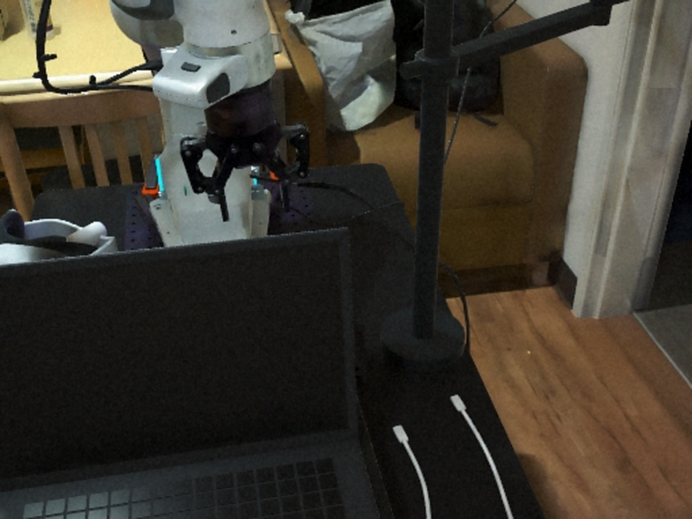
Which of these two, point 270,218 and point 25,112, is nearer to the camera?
point 270,218

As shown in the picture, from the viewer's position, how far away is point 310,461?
30.16 inches

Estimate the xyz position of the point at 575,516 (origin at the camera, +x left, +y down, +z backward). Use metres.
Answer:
(-0.486, 0.546, -1.719)

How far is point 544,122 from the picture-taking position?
2.073 metres

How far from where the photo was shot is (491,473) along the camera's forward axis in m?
0.890

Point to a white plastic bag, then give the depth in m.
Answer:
[350, 75], 2.138 m

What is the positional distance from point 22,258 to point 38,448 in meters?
0.428

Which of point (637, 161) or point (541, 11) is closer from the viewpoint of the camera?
point (637, 161)

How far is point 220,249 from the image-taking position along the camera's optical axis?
692 millimetres

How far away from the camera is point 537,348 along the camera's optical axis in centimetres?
217.1

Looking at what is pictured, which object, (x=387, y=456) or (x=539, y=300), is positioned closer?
(x=387, y=456)

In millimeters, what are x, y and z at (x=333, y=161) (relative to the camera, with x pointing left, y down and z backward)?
(33, -251, -2078)

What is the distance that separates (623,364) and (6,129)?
157.1 cm

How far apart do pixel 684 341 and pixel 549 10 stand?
0.966 m

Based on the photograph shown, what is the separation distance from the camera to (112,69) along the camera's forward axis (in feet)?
5.857

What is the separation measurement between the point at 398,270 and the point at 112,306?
1.926ft

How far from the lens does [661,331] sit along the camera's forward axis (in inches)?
87.26

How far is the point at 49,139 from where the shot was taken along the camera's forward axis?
2183mm
